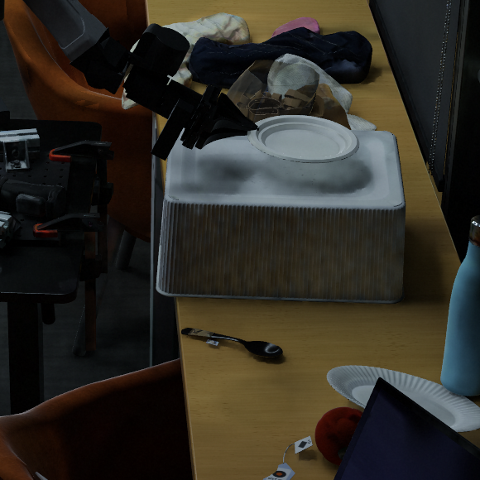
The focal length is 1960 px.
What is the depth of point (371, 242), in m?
2.928
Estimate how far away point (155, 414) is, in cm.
297.2
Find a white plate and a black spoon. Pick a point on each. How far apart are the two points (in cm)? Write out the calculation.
White plate: pixel (332, 142), depth ≈ 302.2 cm
Black spoon: pixel (266, 350), depth ≈ 283.9 cm
Gap across the image ≈ 32.9 cm
Depth gap = 302.2 - 283.9 = 18.3 cm
Total distance = √(gap across the image² + depth gap²) = √(32.9² + 18.3²) = 37.6 cm
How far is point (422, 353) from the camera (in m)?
2.856
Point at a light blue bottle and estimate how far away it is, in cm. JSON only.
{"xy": [473, 363], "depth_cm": 272.9}
